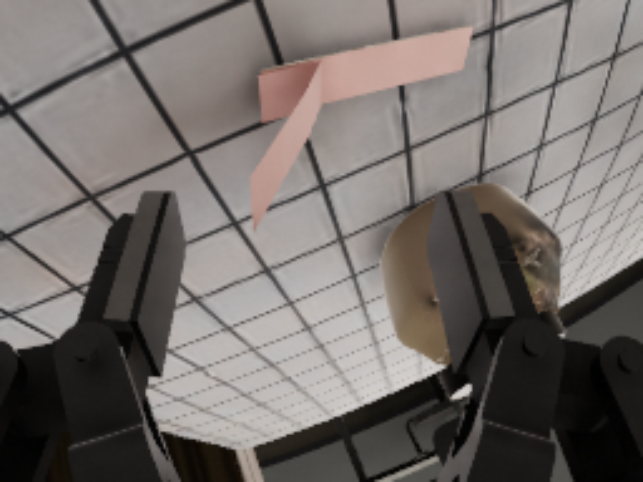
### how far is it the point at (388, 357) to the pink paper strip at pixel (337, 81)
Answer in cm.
around 35.4 cm

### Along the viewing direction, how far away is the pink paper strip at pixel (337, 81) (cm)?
around 15.6 cm

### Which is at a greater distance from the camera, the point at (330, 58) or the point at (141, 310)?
the point at (330, 58)

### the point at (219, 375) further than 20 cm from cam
yes

